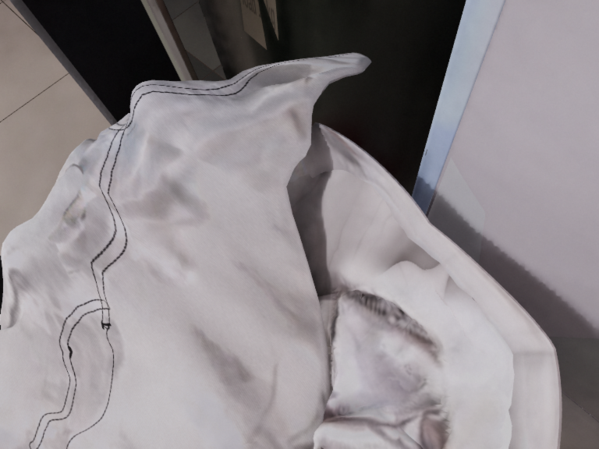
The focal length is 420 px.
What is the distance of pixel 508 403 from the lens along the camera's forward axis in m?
0.215

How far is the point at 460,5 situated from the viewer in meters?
0.415

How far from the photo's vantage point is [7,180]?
125.8 cm

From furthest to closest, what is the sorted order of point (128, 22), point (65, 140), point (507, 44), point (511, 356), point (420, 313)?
point (65, 140), point (128, 22), point (420, 313), point (511, 356), point (507, 44)

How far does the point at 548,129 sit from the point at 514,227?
0.260ft

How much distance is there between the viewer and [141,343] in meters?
0.279

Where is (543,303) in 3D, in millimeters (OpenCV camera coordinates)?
(160, 52, 276)

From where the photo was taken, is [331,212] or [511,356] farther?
[331,212]

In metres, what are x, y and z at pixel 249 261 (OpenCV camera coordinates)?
(-0.033, 0.025, 0.278)

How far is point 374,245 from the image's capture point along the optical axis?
10.37 inches

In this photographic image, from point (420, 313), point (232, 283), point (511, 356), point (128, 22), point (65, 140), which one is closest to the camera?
point (511, 356)

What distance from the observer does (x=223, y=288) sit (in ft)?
0.919

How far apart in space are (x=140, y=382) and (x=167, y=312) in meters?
0.048

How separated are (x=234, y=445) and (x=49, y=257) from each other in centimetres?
16.9

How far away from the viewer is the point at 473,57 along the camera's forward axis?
0.177 metres

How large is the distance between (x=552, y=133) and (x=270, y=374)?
0.213 metres

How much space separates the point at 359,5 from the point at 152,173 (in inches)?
13.72

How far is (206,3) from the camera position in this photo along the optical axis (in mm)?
814

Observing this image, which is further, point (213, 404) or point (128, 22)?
point (128, 22)

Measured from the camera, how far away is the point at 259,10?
62.6 cm

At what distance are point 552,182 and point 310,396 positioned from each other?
0.191m

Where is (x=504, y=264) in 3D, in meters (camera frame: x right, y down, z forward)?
(0.135, 0.027, 0.277)

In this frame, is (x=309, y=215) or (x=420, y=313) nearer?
(x=420, y=313)
